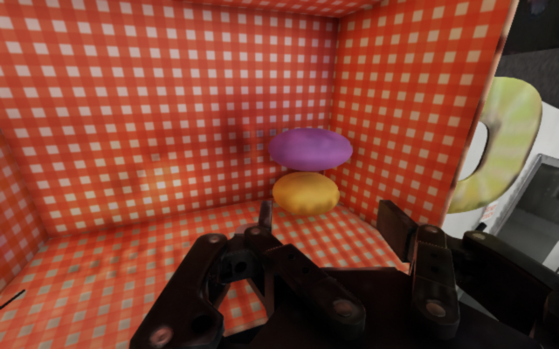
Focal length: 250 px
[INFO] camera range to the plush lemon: 18.5 centimeters
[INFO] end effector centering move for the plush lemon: 0.4 centimeters to the right, 0.7 centimeters up
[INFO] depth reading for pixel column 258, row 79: 17.7 centimeters
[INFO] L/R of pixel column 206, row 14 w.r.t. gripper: Left
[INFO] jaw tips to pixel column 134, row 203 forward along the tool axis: 1.0 centimeters
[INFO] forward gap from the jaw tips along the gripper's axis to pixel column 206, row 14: 1.8 centimeters
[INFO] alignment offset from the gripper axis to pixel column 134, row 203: 13.3 centimeters to the left, 0.0 centimeters up
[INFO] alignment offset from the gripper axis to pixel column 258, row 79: 4.4 centimeters to the left, 8.5 centimeters up
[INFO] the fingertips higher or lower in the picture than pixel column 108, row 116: Lower
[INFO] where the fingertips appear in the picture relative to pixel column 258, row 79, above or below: Below
